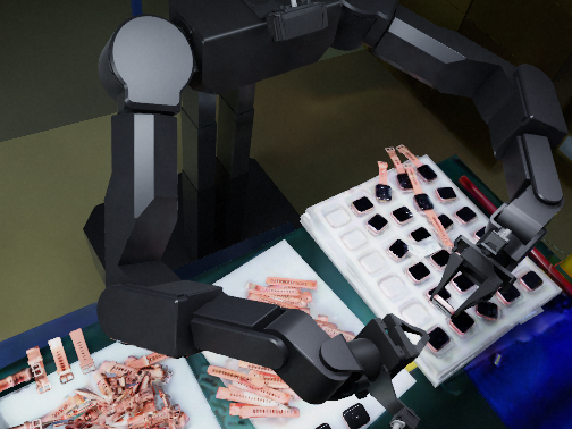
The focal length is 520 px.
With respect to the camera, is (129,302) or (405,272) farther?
(405,272)

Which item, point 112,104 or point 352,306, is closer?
point 352,306

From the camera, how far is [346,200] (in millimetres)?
1128

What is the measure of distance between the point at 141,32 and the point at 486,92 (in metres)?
0.644

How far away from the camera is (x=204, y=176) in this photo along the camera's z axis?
121.2cm

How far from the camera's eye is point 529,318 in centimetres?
100.8

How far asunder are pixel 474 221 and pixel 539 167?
12.51 inches

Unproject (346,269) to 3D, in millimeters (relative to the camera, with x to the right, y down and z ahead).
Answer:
(122, 110, 1040)

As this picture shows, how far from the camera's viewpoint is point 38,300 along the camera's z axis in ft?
5.389

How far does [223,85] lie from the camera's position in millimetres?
834

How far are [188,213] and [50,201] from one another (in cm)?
76.7

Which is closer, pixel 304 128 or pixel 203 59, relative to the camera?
pixel 203 59

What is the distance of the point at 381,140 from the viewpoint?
228.1 cm

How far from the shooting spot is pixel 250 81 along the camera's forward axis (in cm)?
86.4

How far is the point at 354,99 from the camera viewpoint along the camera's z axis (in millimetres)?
2418

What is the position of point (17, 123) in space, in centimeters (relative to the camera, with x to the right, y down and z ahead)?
(-106.3, -36.2, 205.9)

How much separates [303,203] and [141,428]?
1.287 metres
